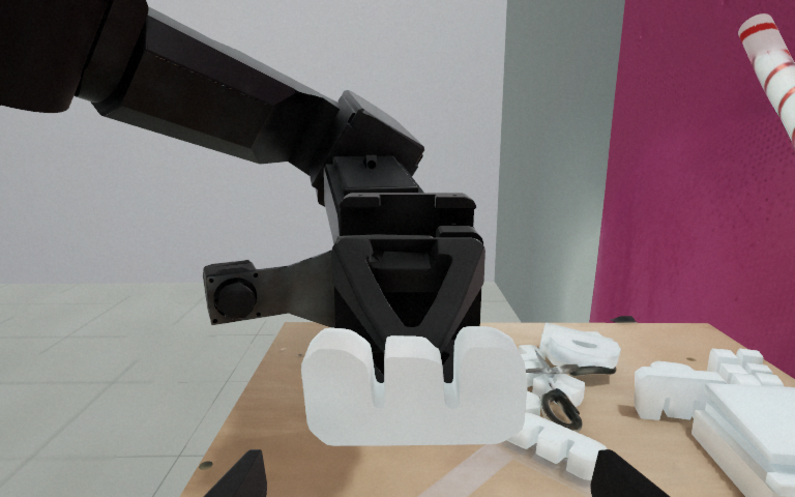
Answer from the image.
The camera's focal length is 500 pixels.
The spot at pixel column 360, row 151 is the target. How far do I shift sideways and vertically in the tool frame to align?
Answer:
Aligning the claw with the spot at pixel column 360, row 151 in the gripper's frame takes 4.4 centimetres to the left and 2.3 centimetres down.
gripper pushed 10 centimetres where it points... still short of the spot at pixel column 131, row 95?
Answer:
yes
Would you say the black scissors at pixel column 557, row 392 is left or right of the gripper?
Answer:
Right, I think.
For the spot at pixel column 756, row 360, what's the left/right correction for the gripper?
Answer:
30.1 centimetres to the right, roughly.
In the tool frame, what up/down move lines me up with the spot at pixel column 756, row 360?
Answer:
The up/down move of the end effector in its own frame that lines it up with the spot at pixel column 756, row 360 is 16.9 centimetres down.
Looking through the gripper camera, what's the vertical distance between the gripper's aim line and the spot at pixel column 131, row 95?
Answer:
Jog 4.6 centimetres up.
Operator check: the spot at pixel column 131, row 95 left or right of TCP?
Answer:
For the spot at pixel column 131, row 95, it's left.
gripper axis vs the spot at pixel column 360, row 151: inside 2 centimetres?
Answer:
no
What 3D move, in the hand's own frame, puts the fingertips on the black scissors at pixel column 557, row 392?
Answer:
You'd move 12.5 centimetres to the right, 18.3 centimetres down and 23.2 centimetres forward.
